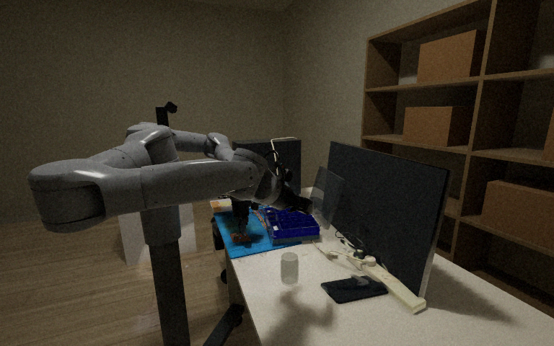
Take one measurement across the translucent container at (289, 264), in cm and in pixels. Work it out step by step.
Real span: about 10.1 cm
Endpoints: (289, 252), (289, 286)
Apparent span = 286 - 252 = 34 px
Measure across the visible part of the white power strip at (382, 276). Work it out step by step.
Real span: about 26.2 cm
Endpoints: (354, 251), (421, 309)
Apparent span = sqrt((421 - 354)^2 + (309 - 251)^2) = 89 px
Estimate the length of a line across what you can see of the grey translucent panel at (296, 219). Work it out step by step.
Real span: about 36.5 cm
Endpoints: (271, 239), (344, 183)
Apparent span = sqrt((344 - 271)^2 + (239 - 183)^2) = 92 px
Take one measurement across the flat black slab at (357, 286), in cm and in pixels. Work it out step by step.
Real span: about 16.2 cm
Endpoints: (326, 293), (377, 282)
Apparent span = sqrt((377 - 326)^2 + (293 - 282)^2) = 52 px
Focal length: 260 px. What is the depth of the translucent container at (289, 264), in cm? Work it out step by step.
Depth = focal length * real span / apparent span = 260 * 10.1 / 34 = 77.2 cm
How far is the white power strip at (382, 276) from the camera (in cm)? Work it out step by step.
Depth = focal length * real span / apparent span = 260 * 26.2 / 89 = 76.5 cm
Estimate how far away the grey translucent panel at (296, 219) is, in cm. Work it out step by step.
Depth = focal length * real span / apparent span = 260 * 36.5 / 92 = 103.2 cm
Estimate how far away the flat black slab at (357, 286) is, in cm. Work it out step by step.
Depth = focal length * real span / apparent span = 260 * 16.2 / 52 = 81.0 cm
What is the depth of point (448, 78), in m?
1.324
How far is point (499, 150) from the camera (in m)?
1.247
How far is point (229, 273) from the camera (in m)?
1.626
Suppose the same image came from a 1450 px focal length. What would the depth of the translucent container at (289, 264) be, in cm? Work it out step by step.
Depth = focal length * real span / apparent span = 1450 * 10.1 / 34 = 430.7 cm
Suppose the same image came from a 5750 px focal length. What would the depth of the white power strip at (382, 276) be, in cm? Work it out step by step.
Depth = focal length * real span / apparent span = 5750 * 26.2 / 89 = 1692.7 cm
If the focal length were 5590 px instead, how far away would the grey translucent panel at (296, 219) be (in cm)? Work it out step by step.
Depth = focal length * real span / apparent span = 5590 * 36.5 / 92 = 2217.8 cm
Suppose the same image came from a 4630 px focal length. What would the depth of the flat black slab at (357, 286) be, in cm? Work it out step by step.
Depth = focal length * real span / apparent span = 4630 * 16.2 / 52 = 1442.4 cm
